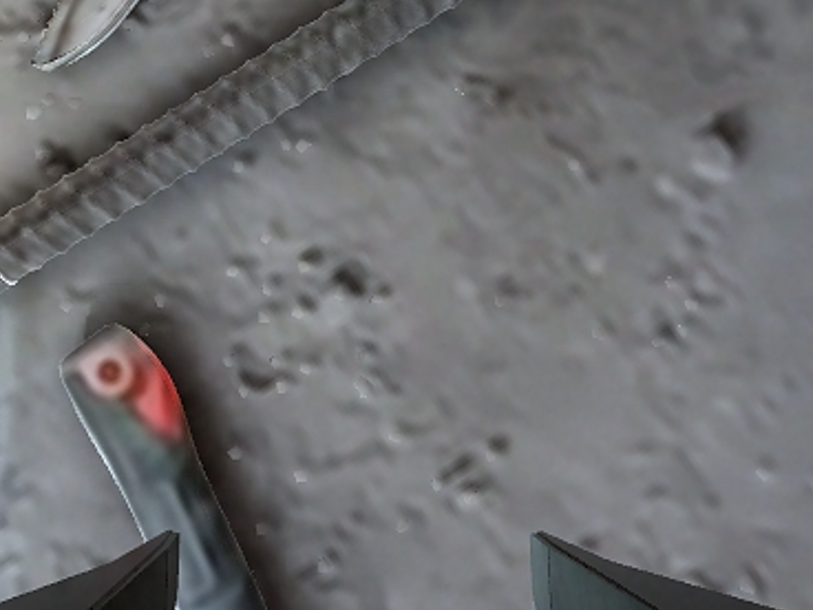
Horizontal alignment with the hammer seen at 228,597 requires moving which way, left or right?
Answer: Left.
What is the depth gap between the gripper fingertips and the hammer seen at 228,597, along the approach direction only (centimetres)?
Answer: 7.4 cm.
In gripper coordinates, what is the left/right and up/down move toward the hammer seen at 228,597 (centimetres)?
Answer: 3.2 cm to the left, then 1.8 cm down.
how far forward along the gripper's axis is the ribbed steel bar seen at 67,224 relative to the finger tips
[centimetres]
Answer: 6.6 cm.
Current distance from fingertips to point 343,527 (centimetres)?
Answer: 9.0 cm.
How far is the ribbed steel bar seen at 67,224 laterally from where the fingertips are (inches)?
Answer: 3.1 in to the left.
